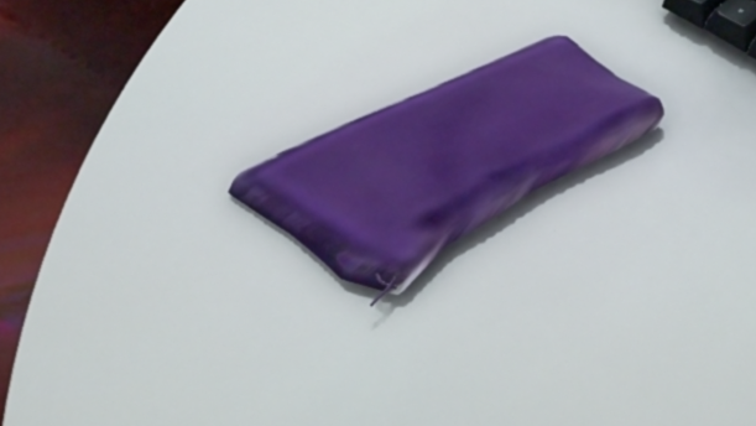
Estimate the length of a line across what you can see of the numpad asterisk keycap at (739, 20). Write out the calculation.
Physical size ≈ 1.7 cm
Edge pixels: (727, 41), (752, 0)
Size in the image = √((752 − 727)² + (41 − 0)²) = 48 px
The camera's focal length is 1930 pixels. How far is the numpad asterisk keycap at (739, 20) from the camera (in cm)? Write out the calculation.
Distance = focal length × physical size / size in the image = 1930 × 1.7 / 48 = 68.4 cm
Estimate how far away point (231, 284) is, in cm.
57.8
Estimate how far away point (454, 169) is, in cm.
59.4
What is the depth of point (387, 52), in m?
0.652
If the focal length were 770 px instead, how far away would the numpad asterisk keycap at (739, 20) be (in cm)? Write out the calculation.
Distance = focal length × physical size / size in the image = 770 × 1.7 / 48 = 27.3 cm
